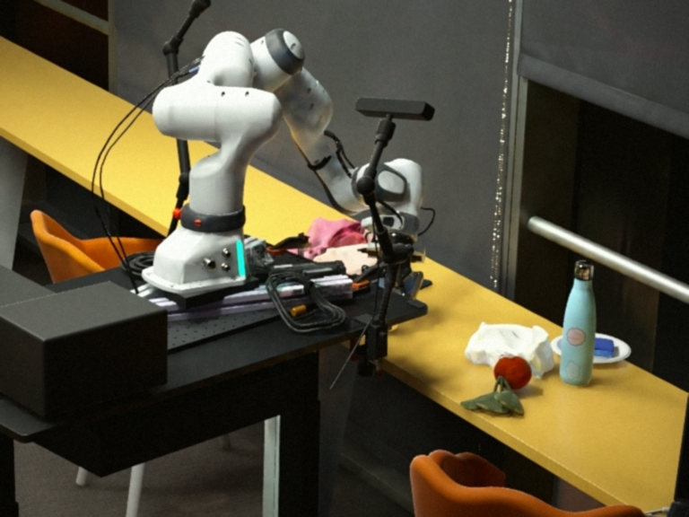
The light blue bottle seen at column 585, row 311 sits 425 centimeters from the camera.
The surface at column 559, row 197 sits 483 centimeters from the camera.
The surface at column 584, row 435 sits 407 centimeters from the camera.
